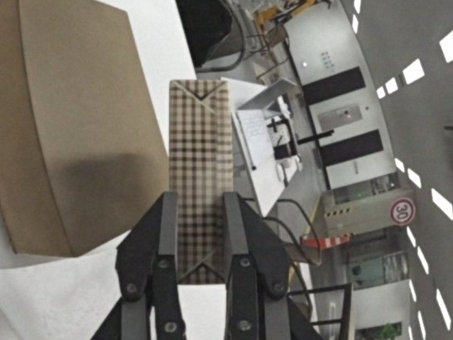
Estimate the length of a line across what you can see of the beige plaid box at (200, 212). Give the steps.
Real size ≈ 9.9 cm
Endpoints: (200, 79), (200, 285)
Size in pixels = 285 − 79 = 206 px
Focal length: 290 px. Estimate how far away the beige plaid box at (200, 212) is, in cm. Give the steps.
Depth = focal length × real size / size in pixels = 290 × 9.9 / 206 = 13.9 cm
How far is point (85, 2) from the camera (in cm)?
24.9
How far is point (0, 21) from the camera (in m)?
0.198
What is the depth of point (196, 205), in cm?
13.0
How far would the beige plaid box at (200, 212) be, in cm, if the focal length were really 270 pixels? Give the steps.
Depth = focal length × real size / size in pixels = 270 × 9.9 / 206 = 13.0 cm
